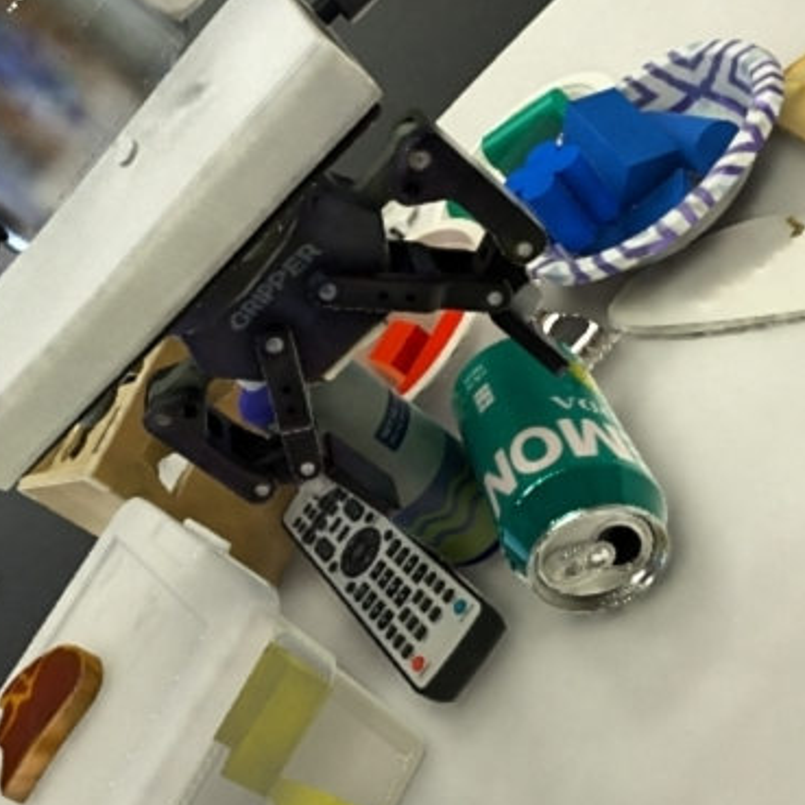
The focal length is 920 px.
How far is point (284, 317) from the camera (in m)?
0.303
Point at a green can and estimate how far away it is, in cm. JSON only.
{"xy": [535, 446], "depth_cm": 35.6}
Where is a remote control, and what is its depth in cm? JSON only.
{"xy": [454, 642], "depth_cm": 39.0}
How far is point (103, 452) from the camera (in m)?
0.521
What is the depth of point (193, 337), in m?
0.305
